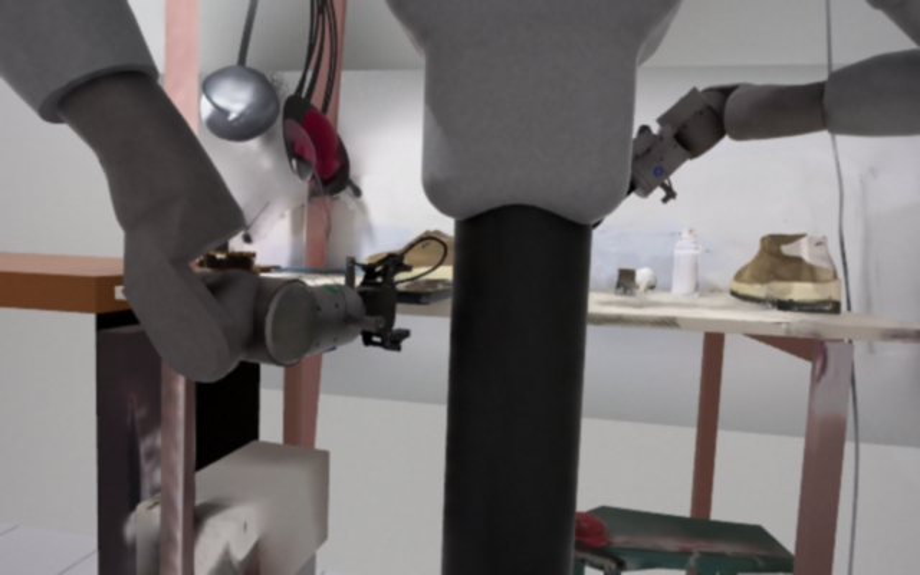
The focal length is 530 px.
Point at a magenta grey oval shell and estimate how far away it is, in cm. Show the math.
Position in the image: (301, 155)
Opposite edges: (295, 125), (309, 178)
Span in pixels = sqrt((309 - 295)**2 + (178 - 125)**2) = 55 px
Physical span ~ 11.2 cm
Depth = focal length * physical span / span in pixels = 530 * 11.2 / 55 = 107.9 cm
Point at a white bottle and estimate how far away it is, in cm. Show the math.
Position in the image: (687, 282)
Opposite edges: (684, 297), (688, 241)
Span in pixels = sqrt((688 - 684)**2 + (297 - 241)**2) = 56 px
Physical span ~ 10.4 cm
Depth = focal length * physical span / span in pixels = 530 * 10.4 / 56 = 98.4 cm
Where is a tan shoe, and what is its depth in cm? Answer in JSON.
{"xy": [792, 278], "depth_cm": 79.4}
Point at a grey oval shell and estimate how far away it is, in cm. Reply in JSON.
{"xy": [232, 109], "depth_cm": 93.9}
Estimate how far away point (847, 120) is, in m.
0.599
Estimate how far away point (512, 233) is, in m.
0.444
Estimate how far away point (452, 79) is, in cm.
43.4
